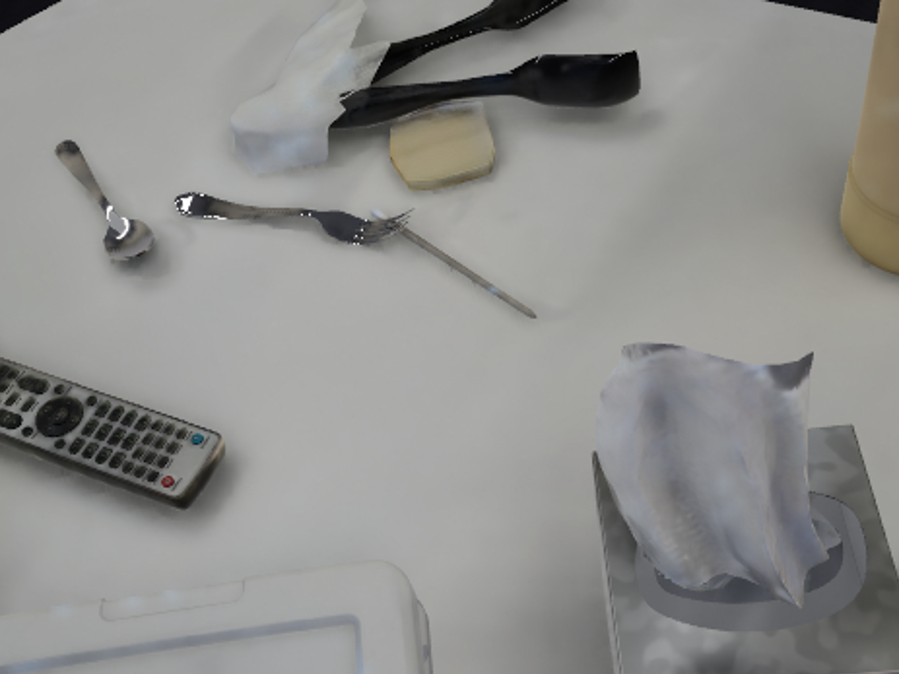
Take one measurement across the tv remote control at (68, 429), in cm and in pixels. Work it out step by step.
Real size ≈ 5.3 cm
Edges: (56, 465), (84, 386)
Size in the image = √((84 − 56)² + (465 − 386)²) = 84 px
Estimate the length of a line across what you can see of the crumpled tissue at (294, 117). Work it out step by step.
Real size ≈ 11.7 cm
Edges: (248, 168), (359, 46)
Size in the image = √((359 − 248)² + (168 − 46)²) = 165 px
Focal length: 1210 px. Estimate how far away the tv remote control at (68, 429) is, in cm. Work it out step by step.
Distance = focal length × real size ÷ size in the image = 1210 × 5.3 ÷ 84 = 76.3 cm
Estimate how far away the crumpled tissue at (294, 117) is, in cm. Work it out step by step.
Distance = focal length × real size ÷ size in the image = 1210 × 11.7 ÷ 165 = 85.8 cm
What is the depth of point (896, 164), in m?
0.662
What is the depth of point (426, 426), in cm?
70.3
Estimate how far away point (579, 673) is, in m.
0.597
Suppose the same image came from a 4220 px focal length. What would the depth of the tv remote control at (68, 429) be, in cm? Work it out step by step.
Distance = focal length × real size ÷ size in the image = 4220 × 5.3 ÷ 84 = 266.3 cm
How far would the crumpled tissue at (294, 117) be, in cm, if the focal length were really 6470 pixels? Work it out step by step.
Distance = focal length × real size ÷ size in the image = 6470 × 11.7 ÷ 165 = 458.8 cm
